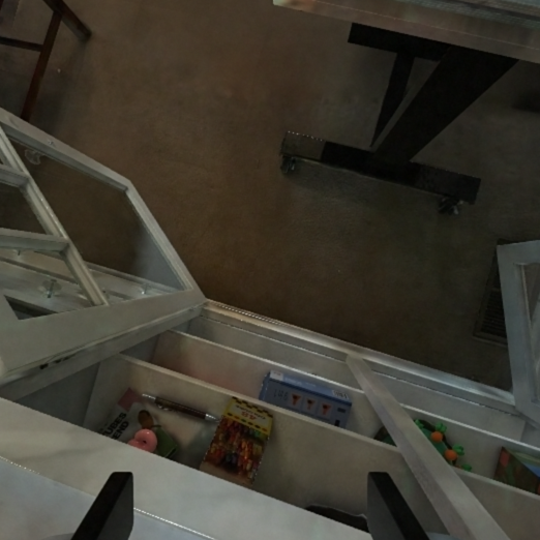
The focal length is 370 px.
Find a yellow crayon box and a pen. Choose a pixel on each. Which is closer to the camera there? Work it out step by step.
Yellow crayon box: pixel (238, 435), depth ≈ 52.9 cm
Pen: pixel (195, 411), depth ≈ 61.2 cm
Compare the depths: 52.9 < 61.2
Closer: yellow crayon box
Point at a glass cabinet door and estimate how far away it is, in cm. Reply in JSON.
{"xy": [0, 215], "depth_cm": 52.7}
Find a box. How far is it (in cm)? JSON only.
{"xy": [517, 470], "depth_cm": 76.4}
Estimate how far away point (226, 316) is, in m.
1.224
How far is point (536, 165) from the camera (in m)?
1.206
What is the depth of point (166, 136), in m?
1.366
